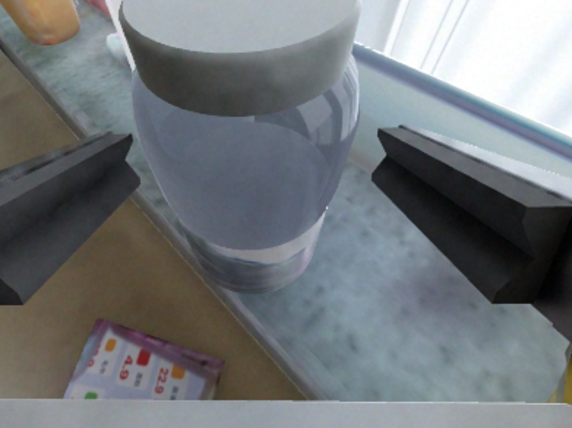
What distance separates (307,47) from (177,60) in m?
0.025

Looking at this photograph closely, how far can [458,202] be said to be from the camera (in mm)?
78

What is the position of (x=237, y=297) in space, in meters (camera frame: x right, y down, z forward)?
(-0.027, 0.043, 0.161)

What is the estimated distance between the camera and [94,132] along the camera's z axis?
0.214 meters

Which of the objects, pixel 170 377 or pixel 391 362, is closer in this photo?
pixel 391 362

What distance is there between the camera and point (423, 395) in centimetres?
14.5

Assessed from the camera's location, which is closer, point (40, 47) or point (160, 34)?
point (160, 34)

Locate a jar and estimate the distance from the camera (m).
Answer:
(255, 216), 0.090 m

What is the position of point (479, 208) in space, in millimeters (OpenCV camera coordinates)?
(38, -2, 69)

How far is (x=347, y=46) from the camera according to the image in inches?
2.72

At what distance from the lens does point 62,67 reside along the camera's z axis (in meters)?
0.254

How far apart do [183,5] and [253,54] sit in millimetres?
26

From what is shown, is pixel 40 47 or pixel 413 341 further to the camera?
pixel 40 47

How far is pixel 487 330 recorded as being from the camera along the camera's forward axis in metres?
0.162

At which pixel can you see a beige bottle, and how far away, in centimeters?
(40, 6), 24.0 centimeters

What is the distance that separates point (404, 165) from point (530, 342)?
11.8cm

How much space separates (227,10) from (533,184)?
0.070 m

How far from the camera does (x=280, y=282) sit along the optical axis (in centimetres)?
15.0

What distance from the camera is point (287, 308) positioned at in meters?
0.158
